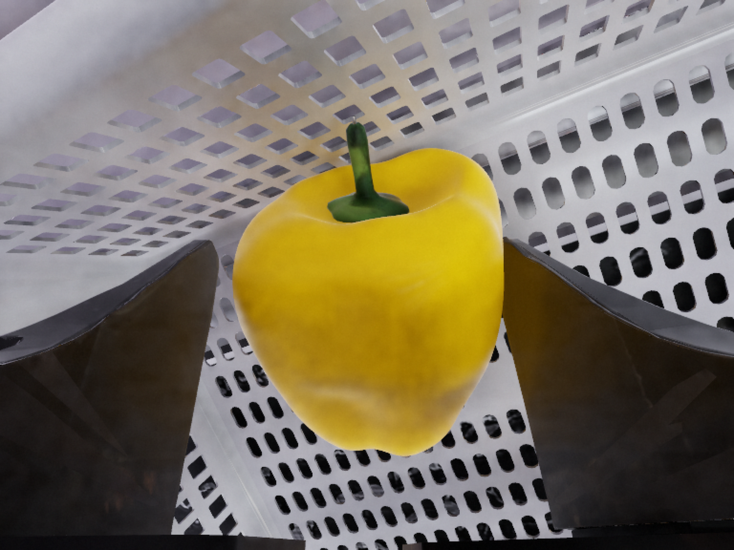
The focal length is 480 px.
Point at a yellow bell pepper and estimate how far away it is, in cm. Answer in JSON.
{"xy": [356, 360], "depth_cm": 11.1}
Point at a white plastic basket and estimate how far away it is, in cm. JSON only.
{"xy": [90, 49], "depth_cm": 7.4}
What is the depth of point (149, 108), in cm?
9.2
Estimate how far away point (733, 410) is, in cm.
6.3
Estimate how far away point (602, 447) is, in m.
0.095
